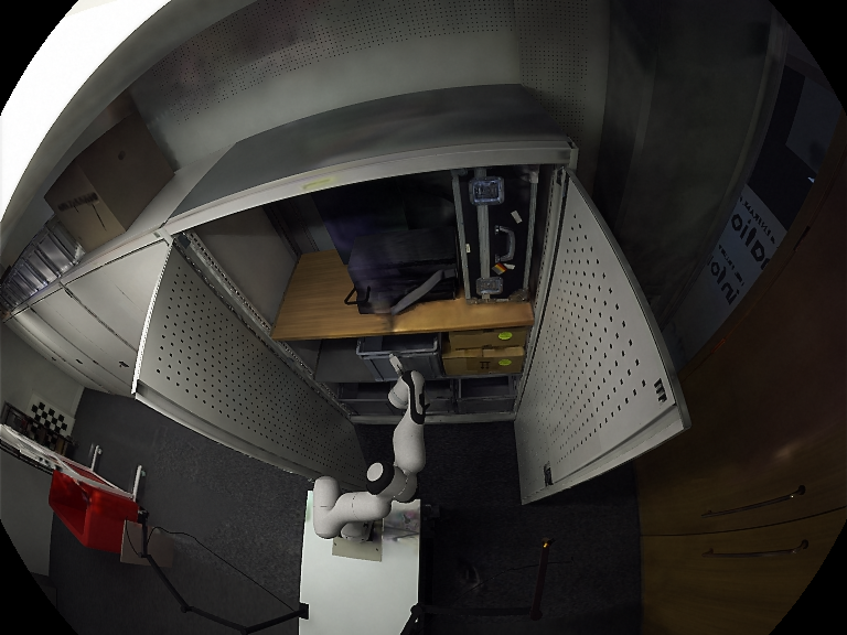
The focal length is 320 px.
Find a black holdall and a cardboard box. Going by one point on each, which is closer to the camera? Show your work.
Black holdall: pixel (401, 260), depth ≈ 134.2 cm
Cardboard box: pixel (474, 365), depth ≈ 164.0 cm
Depths: 134.2 < 164.0
Answer: black holdall
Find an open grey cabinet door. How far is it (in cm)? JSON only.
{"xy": [599, 357], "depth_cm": 61.4}
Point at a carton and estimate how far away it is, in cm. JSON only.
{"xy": [85, 204], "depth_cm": 80.6}
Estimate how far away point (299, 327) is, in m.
1.474
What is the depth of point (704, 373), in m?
1.150
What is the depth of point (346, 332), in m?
1.409
